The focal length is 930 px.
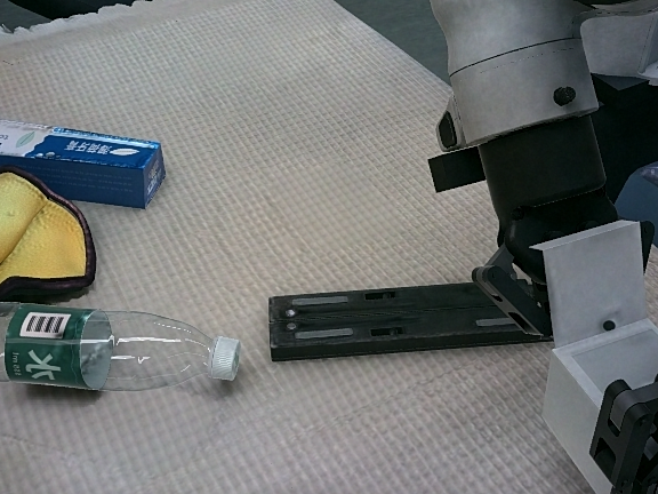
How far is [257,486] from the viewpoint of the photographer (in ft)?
2.103

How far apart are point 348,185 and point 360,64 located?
24.3cm

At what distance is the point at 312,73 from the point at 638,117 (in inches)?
15.09

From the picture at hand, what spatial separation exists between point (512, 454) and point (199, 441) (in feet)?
0.736

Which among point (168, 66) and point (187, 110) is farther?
point (168, 66)

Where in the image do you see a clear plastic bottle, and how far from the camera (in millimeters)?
(22, 351), 674 millimeters

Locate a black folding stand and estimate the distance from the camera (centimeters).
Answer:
(380, 321), 73.8 centimeters

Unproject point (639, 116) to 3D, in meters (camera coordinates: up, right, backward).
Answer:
(0.153, 0.362, -1.071)

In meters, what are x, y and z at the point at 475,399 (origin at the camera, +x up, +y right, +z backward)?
(-0.115, 0.110, -0.696)

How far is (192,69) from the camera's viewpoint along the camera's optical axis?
1101 millimetres

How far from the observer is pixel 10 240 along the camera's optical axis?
2.690 feet

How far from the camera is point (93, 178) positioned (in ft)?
2.891

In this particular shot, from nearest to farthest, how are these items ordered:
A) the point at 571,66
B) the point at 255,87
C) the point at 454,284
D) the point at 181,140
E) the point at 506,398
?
the point at 571,66 → the point at 506,398 → the point at 454,284 → the point at 181,140 → the point at 255,87

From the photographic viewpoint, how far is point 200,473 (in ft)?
2.134

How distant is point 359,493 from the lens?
63.5 centimetres

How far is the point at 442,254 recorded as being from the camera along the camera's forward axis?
82.6 centimetres

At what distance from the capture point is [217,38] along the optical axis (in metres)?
1.163

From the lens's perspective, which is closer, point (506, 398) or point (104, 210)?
point (506, 398)

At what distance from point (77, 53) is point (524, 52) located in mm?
724
